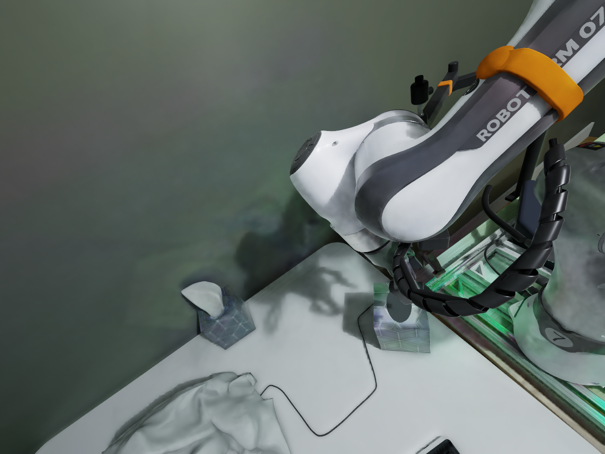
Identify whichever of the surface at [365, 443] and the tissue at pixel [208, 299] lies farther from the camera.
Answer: tissue at pixel [208, 299]
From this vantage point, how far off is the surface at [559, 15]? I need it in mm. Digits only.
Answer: 139
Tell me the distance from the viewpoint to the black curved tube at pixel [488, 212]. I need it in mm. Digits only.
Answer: 702
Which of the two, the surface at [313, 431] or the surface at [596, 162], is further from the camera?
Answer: surface at [313, 431]
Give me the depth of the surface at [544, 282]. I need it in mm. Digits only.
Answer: 491
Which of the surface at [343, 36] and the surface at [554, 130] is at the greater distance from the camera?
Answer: surface at [554, 130]
